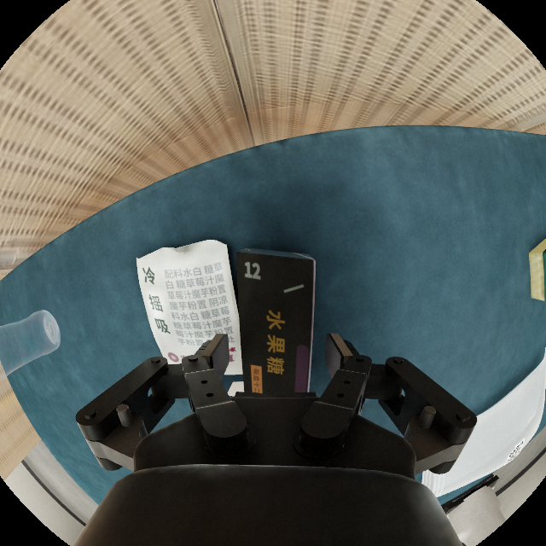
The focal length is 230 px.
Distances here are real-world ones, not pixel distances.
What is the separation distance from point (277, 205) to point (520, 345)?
1.267 feet

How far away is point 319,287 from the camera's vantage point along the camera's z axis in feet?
0.62

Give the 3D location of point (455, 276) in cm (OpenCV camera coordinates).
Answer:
(18.0, 0.4, 18.2)

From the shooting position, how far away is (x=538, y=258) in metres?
0.16

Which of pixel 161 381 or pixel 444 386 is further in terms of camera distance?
pixel 444 386

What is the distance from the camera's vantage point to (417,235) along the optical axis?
0.18m

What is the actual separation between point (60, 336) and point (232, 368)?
239 millimetres

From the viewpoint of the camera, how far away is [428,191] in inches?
6.87

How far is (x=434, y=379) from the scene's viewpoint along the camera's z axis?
195 mm

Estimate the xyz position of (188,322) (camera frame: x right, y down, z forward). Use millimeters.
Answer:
(-66, 38, 171)

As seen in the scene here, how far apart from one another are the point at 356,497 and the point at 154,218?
0.710ft

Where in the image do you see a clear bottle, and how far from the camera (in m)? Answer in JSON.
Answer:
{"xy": [34, 342], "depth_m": 0.158}

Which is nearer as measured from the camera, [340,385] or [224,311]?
[340,385]

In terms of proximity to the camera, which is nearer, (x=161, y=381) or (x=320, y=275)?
(x=161, y=381)

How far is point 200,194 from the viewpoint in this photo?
182 mm

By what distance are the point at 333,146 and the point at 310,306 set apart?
13.4 cm

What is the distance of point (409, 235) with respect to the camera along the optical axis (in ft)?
0.59

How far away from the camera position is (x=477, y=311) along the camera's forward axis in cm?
18.5
